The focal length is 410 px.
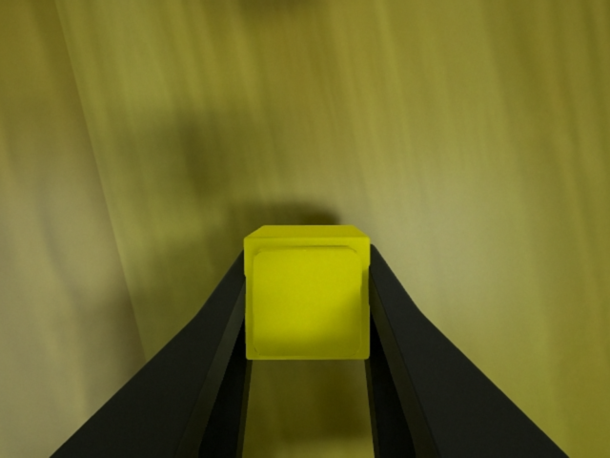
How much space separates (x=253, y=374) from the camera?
0.528ft

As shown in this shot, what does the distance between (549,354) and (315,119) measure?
0.130 m

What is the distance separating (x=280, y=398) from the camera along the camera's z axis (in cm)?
16.2

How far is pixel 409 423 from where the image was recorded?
6.9cm

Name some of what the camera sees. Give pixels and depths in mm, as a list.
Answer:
- yellow square brick [289,284]: 98 mm

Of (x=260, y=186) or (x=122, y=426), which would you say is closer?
(x=122, y=426)

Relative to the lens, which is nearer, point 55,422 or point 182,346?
point 182,346

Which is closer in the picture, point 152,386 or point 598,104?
point 152,386

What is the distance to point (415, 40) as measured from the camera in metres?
0.150

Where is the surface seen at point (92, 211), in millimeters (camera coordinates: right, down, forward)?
(-80, -7, 156)

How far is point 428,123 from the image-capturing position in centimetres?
15.3

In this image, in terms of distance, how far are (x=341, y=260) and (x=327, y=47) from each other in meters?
0.092

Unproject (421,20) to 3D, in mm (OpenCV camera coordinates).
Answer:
(43, -77, 150)

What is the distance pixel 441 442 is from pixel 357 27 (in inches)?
5.51

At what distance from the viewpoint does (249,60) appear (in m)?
0.151

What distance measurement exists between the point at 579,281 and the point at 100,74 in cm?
19.8

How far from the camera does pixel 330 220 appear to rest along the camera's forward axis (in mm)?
156

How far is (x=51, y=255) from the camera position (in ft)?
0.517
